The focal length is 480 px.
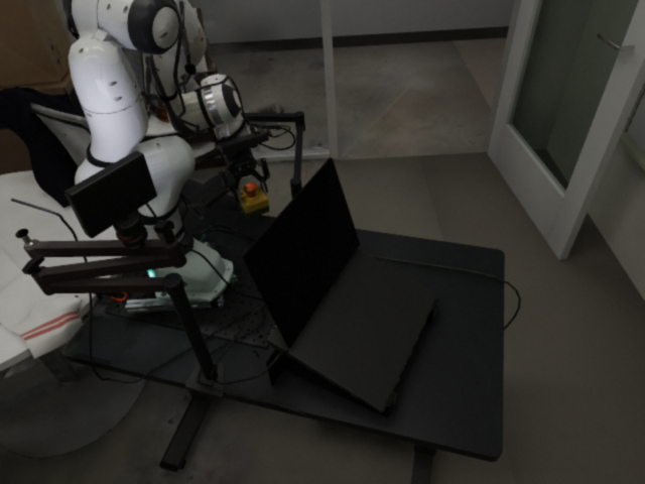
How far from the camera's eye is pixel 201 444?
1.77m

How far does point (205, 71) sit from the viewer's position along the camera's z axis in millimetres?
2526

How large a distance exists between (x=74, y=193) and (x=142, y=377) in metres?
0.57

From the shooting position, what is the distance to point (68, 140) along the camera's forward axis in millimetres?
1602

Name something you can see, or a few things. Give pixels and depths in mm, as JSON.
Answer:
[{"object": "stop button", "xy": [257, 202], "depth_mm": 1362}, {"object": "laptop", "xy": [330, 284], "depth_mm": 1126}]

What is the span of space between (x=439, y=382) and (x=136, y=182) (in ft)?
2.49

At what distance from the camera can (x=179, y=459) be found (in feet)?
5.38

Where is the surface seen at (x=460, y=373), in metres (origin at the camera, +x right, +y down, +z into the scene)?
(0.312, 0.298, 1.091)

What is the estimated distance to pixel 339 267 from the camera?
115.4cm

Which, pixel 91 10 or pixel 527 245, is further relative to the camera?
pixel 527 245

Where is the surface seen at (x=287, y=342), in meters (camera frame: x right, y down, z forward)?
(-0.073, 0.210, 1.007)

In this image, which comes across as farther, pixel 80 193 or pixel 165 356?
pixel 165 356

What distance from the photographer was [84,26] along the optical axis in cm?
84.4

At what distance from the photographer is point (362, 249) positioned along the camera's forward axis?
4.571 feet

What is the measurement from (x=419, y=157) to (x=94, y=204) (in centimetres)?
251.8

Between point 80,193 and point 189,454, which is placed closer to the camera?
point 80,193

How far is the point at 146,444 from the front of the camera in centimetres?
178.1

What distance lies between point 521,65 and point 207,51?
1620 mm
